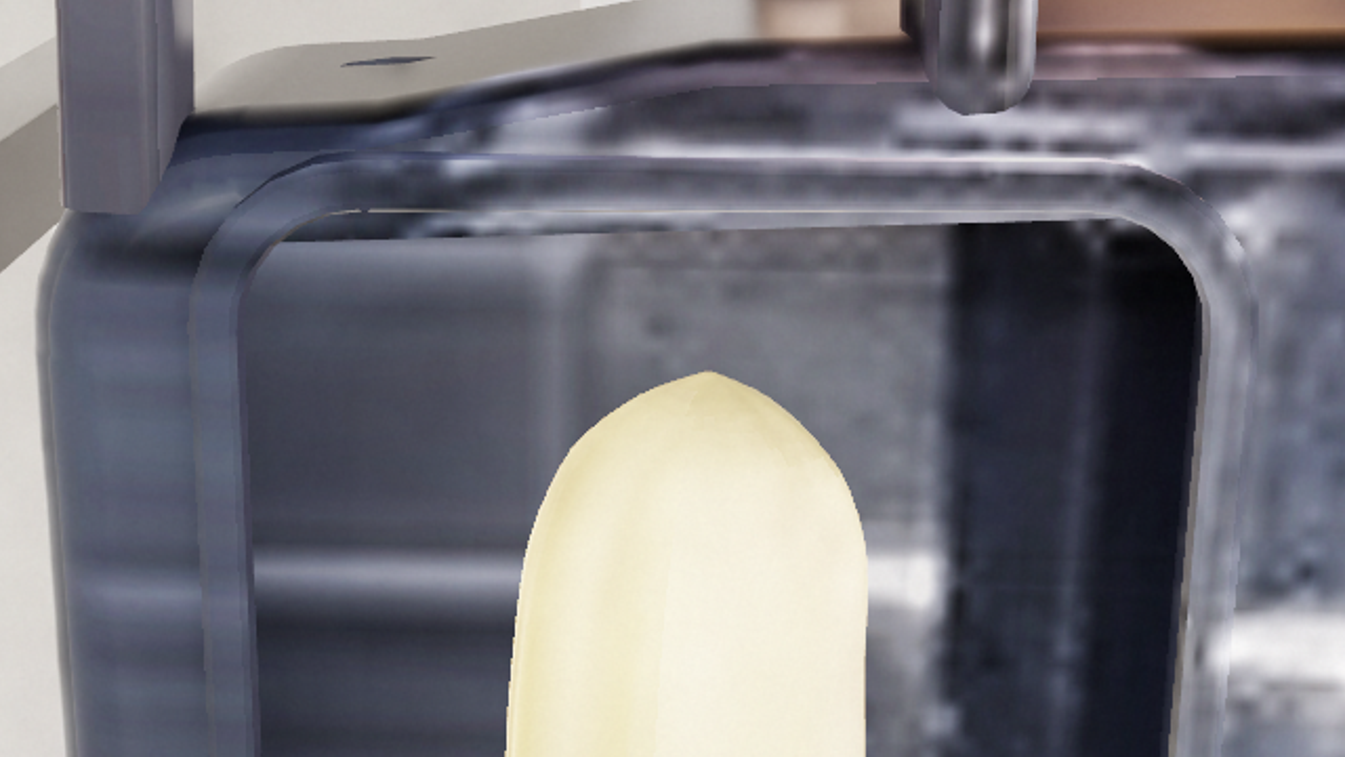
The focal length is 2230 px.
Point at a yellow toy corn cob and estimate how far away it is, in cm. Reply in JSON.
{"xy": [728, 747], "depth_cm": 18.0}
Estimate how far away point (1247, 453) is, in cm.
18.6
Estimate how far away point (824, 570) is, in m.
0.181
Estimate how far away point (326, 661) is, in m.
0.224
